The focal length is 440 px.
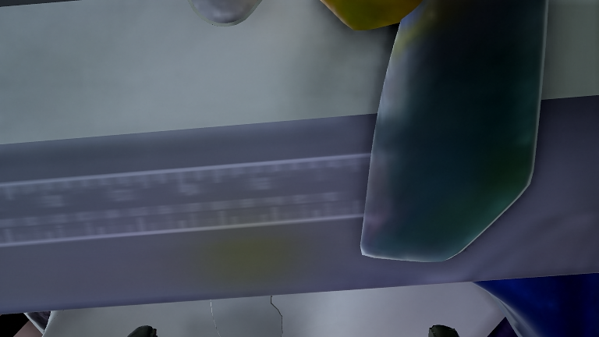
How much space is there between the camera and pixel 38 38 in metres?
0.146

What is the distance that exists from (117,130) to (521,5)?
137 millimetres

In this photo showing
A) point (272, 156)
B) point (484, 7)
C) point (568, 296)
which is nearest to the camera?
point (484, 7)

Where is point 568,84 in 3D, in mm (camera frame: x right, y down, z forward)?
(92, -29, 152)

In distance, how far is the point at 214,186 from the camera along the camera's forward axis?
0.161 meters

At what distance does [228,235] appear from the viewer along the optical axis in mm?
166

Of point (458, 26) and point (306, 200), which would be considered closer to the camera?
point (458, 26)

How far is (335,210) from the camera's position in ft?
0.537

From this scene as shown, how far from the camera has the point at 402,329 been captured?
0.432 metres

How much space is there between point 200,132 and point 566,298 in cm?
32.1

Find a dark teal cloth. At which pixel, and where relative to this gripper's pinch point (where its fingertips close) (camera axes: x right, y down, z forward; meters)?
[467, 69], offset (0.054, -0.070, 0.041)

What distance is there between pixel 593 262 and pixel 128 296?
181 millimetres

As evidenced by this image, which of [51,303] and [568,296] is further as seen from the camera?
[568,296]

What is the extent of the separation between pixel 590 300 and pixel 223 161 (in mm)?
315

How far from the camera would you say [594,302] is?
1.077ft

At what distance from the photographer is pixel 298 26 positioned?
0.146 meters

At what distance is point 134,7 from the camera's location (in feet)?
0.472

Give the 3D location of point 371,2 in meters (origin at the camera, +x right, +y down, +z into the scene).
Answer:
(0.022, -0.051, 0.136)
